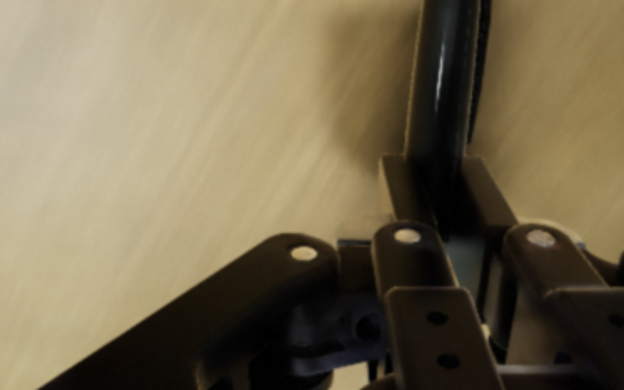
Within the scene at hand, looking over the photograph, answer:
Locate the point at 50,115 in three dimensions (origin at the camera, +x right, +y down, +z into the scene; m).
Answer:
(-0.062, -0.019, 0.173)

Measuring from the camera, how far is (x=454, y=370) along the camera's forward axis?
3.48 inches

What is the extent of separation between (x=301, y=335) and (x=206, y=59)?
0.075 meters

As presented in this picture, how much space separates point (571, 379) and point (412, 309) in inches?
0.90

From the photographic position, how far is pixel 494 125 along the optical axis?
17.6cm

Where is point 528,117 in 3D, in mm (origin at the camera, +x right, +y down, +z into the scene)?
(52, -18, 175)

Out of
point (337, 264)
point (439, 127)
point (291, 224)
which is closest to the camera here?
point (337, 264)

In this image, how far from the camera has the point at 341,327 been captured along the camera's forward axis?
124mm

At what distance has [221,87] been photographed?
0.560 feet

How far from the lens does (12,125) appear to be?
0.174 meters

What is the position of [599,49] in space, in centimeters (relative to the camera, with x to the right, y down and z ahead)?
(6.6, -3.4, 16.8)

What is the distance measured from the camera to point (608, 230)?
7.42 inches

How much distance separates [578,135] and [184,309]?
11.4 cm

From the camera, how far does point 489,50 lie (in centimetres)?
16.8

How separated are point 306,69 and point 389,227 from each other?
0.056 metres

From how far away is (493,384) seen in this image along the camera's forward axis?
86 mm

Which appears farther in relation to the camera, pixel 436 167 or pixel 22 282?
pixel 22 282

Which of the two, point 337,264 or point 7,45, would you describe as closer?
point 337,264

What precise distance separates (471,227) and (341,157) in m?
0.043

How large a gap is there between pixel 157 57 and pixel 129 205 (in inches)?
1.54

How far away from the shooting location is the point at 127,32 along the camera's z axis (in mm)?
165

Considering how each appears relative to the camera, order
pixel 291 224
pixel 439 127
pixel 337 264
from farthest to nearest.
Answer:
pixel 291 224
pixel 439 127
pixel 337 264

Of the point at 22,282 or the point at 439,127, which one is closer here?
the point at 439,127
